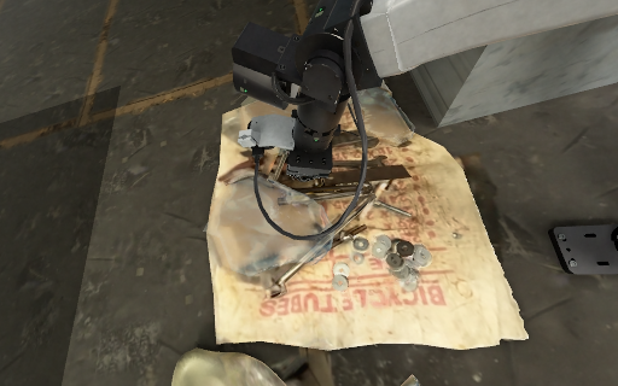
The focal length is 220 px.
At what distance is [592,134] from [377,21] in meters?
0.525

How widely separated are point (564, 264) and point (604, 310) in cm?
6.8

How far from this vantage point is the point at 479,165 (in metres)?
0.399

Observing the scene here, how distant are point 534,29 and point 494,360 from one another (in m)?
0.397

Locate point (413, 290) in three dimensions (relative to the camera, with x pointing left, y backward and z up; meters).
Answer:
(-0.164, -0.339, -0.152)

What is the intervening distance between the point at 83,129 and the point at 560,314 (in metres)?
1.123

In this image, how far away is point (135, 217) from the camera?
1.613 ft

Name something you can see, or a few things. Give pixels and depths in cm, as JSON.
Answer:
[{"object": "long wrench", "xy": [274, 293], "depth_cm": 34.8}, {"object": "long metal rod", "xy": [347, 194], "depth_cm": 40.1}, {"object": "dark brown metal strip", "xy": [374, 173], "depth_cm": 41.5}, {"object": "beige sack", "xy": [310, 309], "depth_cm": 35.5}]

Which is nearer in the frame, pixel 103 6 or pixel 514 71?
pixel 514 71

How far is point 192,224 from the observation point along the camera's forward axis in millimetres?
460

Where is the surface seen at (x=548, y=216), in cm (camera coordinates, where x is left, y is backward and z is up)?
(-39.0, -35.2, -3.8)

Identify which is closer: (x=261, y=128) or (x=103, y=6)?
(x=261, y=128)

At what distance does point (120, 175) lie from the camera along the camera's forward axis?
0.544m

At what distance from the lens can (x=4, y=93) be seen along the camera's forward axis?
0.776 metres

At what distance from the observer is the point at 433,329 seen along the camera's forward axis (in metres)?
0.314

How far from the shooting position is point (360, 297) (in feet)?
1.146

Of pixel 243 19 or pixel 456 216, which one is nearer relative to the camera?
pixel 456 216

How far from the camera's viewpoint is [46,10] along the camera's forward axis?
957mm
